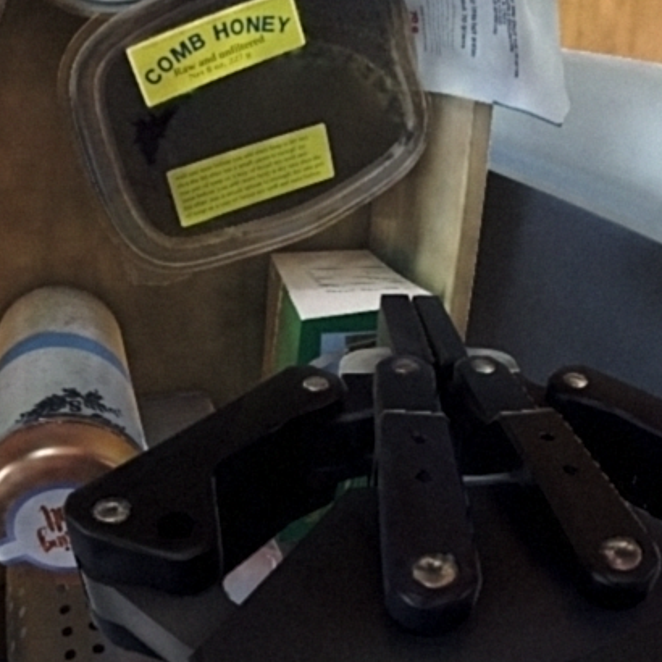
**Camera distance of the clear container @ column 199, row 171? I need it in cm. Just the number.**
24.0

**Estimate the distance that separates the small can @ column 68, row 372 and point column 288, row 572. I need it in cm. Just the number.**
17.3

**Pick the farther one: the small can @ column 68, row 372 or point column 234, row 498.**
small can @ column 68, row 372

